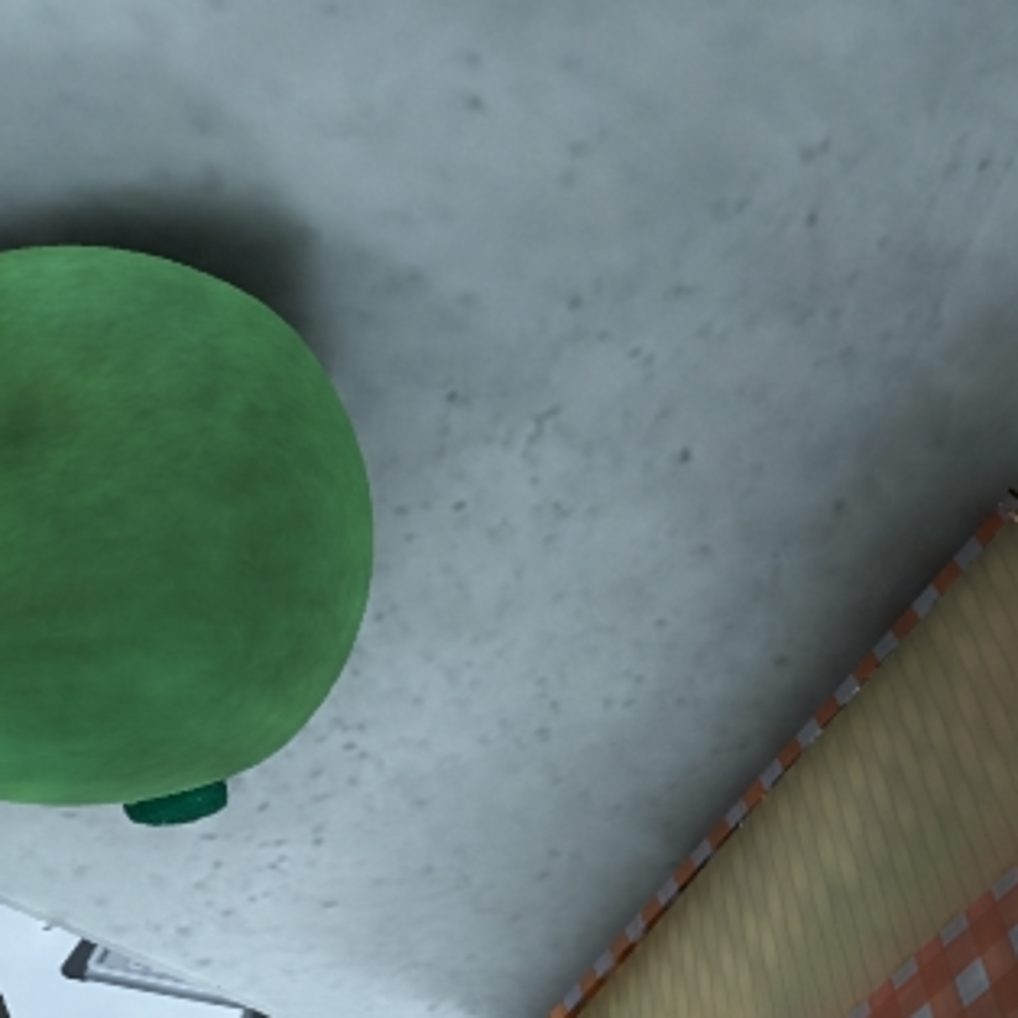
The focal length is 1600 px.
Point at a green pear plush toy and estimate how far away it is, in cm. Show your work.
Location: (82, 510)
Endpoints: (19, 803), (111, 249)
Size in pixels = sqrt((111 - 19)^2 + (803 - 249)^2) = 562 px
True size ≈ 5.7 cm
Depth = focal length * true size / size in pixels = 1600 * 5.7 / 562 = 16.2 cm
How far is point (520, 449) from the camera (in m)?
0.217
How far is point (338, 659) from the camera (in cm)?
17.3
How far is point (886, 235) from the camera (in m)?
0.208
